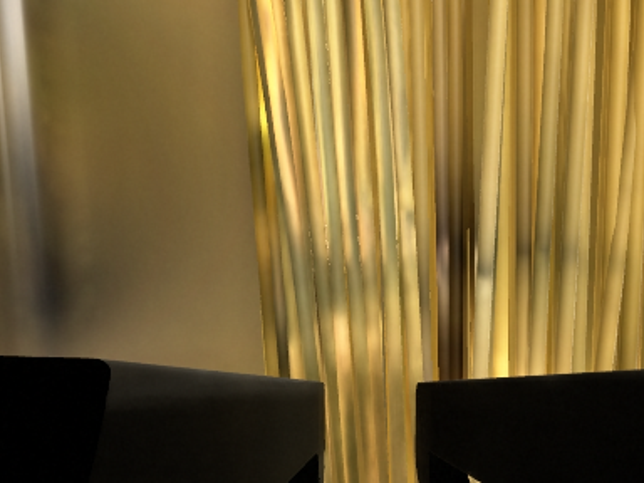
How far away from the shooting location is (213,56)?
0.104 metres

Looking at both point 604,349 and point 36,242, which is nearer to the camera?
point 36,242

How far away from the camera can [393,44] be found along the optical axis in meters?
0.103

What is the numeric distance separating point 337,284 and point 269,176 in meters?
0.032

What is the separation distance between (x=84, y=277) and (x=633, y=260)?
0.110m

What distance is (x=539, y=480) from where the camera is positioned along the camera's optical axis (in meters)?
0.033

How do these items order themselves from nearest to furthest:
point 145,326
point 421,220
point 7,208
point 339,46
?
point 7,208 < point 145,326 < point 339,46 < point 421,220

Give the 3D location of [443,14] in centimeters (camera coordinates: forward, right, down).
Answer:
(11.8, 3.0, -5.7)

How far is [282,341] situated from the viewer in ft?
0.420

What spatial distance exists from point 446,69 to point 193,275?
0.080 meters

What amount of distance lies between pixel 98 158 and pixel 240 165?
0.047 meters

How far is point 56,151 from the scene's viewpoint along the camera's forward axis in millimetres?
65

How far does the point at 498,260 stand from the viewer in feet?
0.388

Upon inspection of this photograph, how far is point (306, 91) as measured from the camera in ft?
0.361

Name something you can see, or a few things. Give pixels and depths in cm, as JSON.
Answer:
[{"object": "thin yellow stick", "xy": [349, 202], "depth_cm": 11.2}]

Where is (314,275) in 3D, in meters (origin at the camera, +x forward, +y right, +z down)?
(0.123, -0.002, 0.009)

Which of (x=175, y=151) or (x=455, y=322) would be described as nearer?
(x=175, y=151)

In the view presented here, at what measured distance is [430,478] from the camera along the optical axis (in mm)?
69
